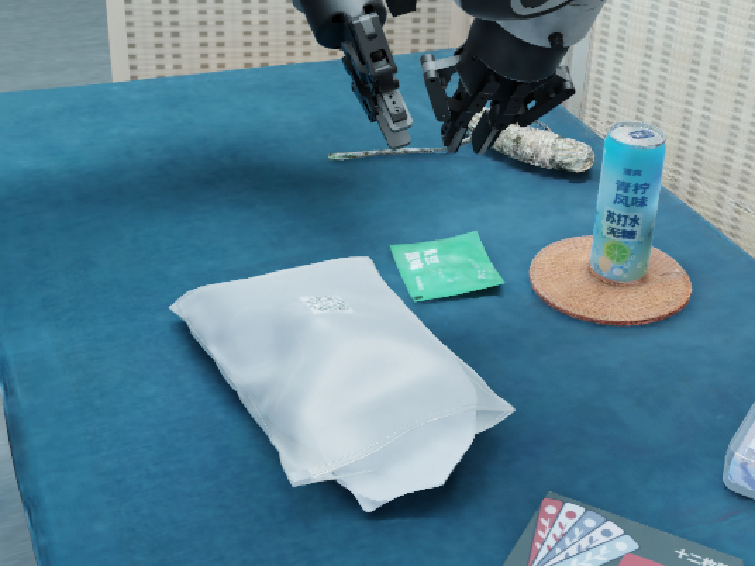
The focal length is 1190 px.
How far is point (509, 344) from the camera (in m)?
1.04
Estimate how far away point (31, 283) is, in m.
1.07
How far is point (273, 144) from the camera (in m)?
1.36
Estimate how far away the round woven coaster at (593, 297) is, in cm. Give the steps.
Physical size ≈ 15.6 cm
Edge pixels: (529, 266), (689, 298)
Size in the image = √((689 − 529)² + (298 − 266)²) = 163 px
Depth = focal length × physical size ÷ size in the image = 1190 × 15.6 ÷ 163 = 113.9 cm
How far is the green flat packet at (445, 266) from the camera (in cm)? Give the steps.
Physical size ≈ 8.7 cm
Edge pixels: (400, 274), (489, 259)
Size in the image = √((489 − 400)² + (274 − 259)²) = 90 px
Depth = focal length × physical size ÷ size in the image = 1190 × 8.7 ÷ 90 = 115.0 cm
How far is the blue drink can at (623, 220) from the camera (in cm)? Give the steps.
Physical size ≈ 15.4 cm
Edge pixels: (615, 282), (638, 121)
Size in the image = √((638 − 615)² + (282 − 121)²) = 163 px
Depth = focal length × physical size ÷ size in the image = 1190 × 15.4 ÷ 163 = 112.4 cm
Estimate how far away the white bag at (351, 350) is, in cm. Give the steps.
Physical size ≈ 15.2 cm
Edge pixels: (253, 419), (409, 311)
Size in the image = √((409 − 253)² + (419 − 311)²) = 190 px
Depth = focal length × physical size ÷ size in the image = 1190 × 15.2 ÷ 190 = 95.2 cm
